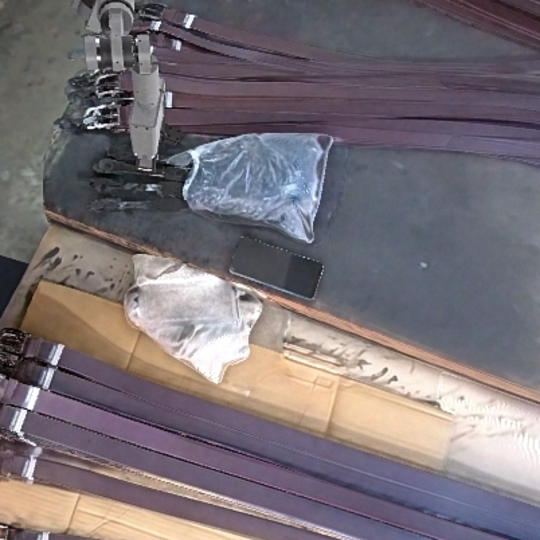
Out of pixel (306, 125) and the purple belt @ (290, 481), closest to the camera is the purple belt @ (290, 481).
The range from the camera to pixel (370, 457) is 126 cm.
Looking through the camera, pixel (12, 535) is about 116 cm away.
